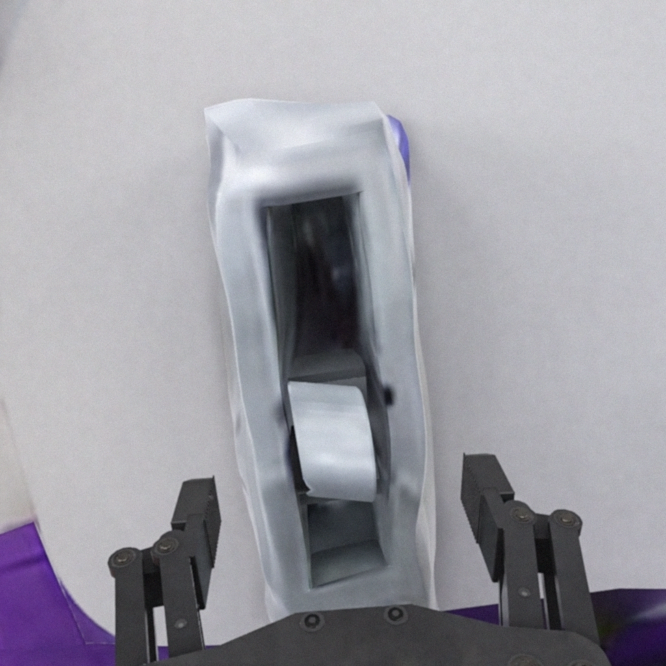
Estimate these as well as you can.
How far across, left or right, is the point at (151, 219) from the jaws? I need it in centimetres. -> 7 cm to the left
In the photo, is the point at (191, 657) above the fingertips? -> no
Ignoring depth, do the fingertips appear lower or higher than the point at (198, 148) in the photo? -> lower
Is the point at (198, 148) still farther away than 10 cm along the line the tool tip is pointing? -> yes
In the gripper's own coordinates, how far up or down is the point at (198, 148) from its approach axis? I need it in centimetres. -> 7 cm up
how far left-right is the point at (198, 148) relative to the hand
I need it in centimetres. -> 5 cm to the left
